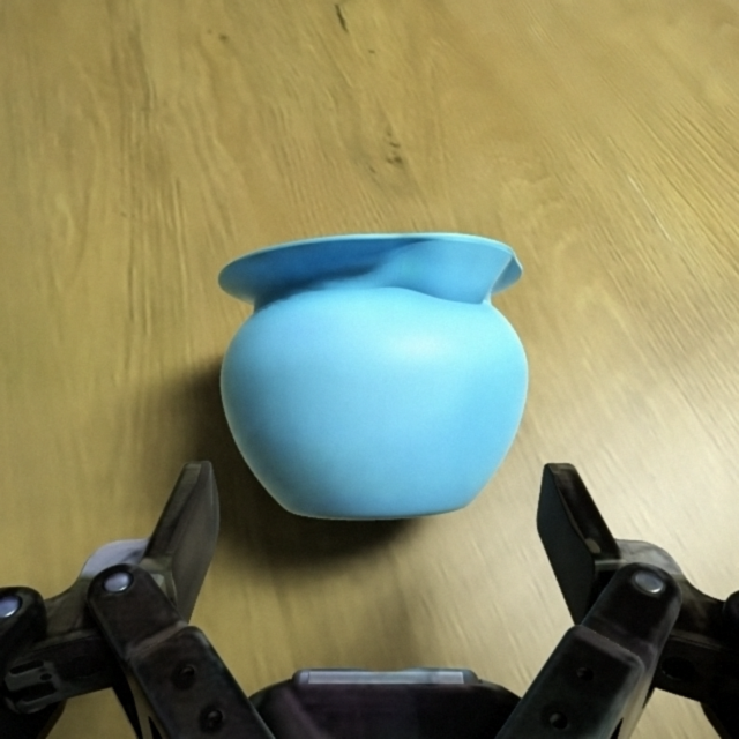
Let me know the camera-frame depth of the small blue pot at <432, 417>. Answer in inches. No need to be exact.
6 inches
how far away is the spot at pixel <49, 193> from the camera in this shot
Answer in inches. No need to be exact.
12 inches
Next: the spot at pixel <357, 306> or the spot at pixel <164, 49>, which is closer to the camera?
the spot at pixel <357, 306>
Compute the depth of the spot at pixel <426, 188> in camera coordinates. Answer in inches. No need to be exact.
12 inches
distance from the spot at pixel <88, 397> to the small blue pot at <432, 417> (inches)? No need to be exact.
6 inches
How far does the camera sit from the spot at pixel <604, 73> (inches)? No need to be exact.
14 inches
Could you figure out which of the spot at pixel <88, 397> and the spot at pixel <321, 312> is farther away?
the spot at pixel <88, 397>
